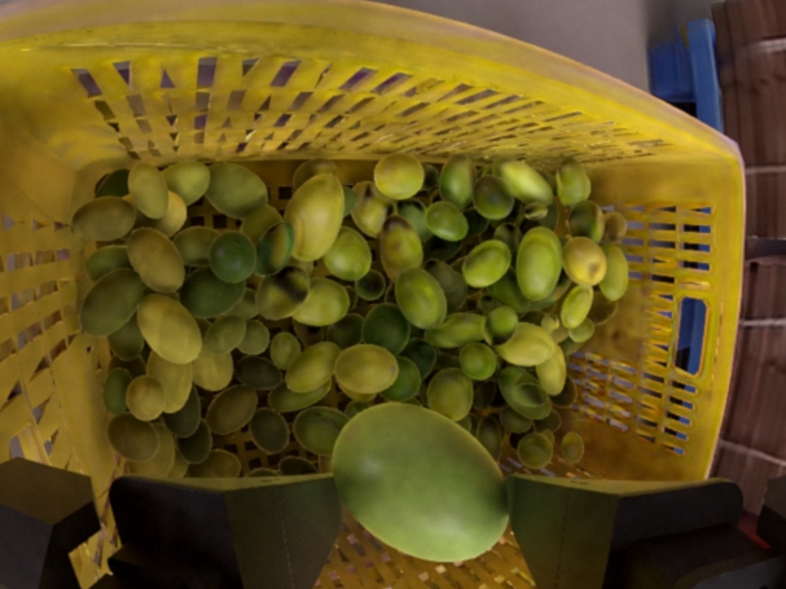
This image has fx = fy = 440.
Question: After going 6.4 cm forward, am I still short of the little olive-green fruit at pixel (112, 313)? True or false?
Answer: true

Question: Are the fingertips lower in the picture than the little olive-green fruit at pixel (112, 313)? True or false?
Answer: true

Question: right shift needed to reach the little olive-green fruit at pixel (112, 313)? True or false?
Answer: false

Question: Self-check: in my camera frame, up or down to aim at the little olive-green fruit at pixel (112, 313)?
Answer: up

